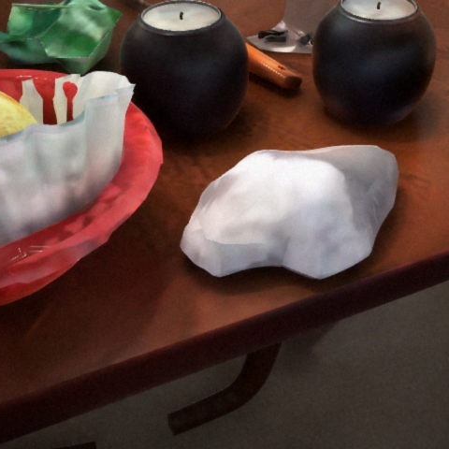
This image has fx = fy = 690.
Would a ruler show the crumpled white tissue as wider than 2cm? Answer yes or no.
Answer:
Yes.
Of the two, the red bowl near (26,271) and the crumpled white tissue, which one is farther back? Answer in a sentence.
Answer:
Of the red bowl near (26,271) and the crumpled white tissue, the camera is farther from the crumpled white tissue.
Nearer to camera: the tea light near (196,10), or the green crumpled wrapper near (28,36)? Answer in a sentence.
Answer:
Between the tea light near (196,10) and the green crumpled wrapper near (28,36), the one more in the foreground is the tea light.
